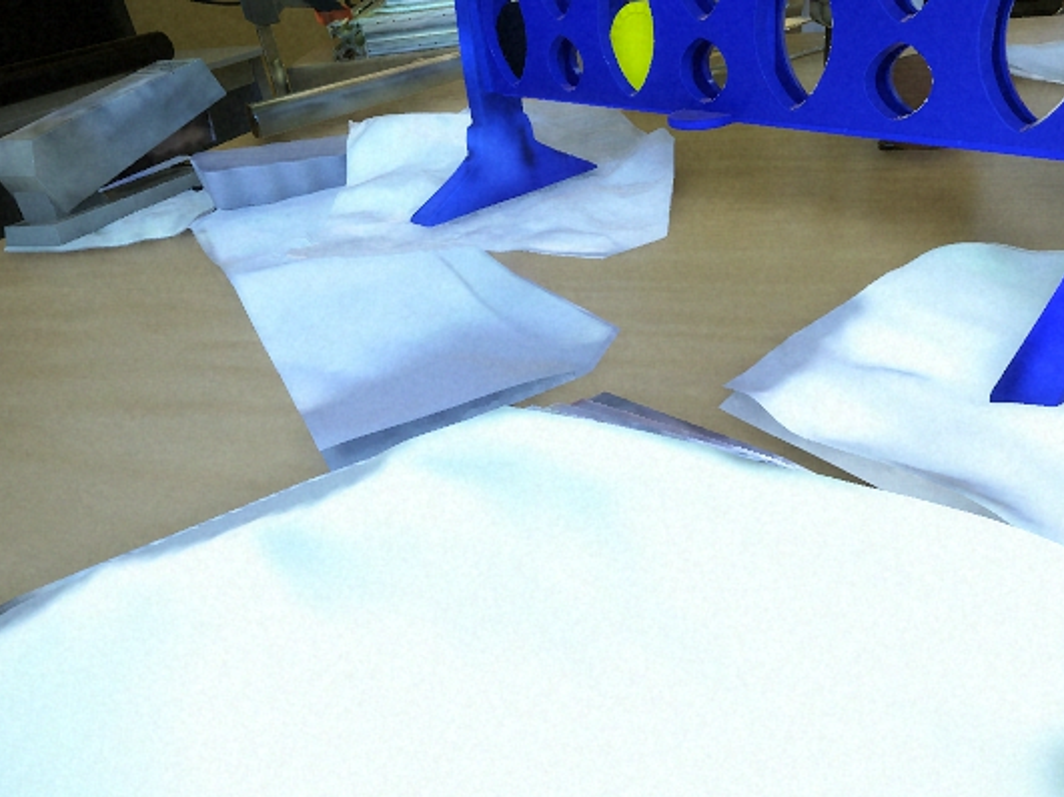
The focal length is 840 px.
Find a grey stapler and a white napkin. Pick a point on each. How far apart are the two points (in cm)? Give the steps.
Grey stapler: pixel (175, 105), depth ≈ 44.8 cm
White napkin: pixel (183, 207), depth ≈ 42.0 cm
Offset across the image ≈ 6.6 cm
Depth offset = 44.8 - 42.0 = 2.8 cm
Distance = √(offset across the image² + depth offset²) = √(6.6² + 2.8²) = 7.2 cm
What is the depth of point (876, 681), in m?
0.121
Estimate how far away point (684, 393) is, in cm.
23.1
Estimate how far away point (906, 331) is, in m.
0.233
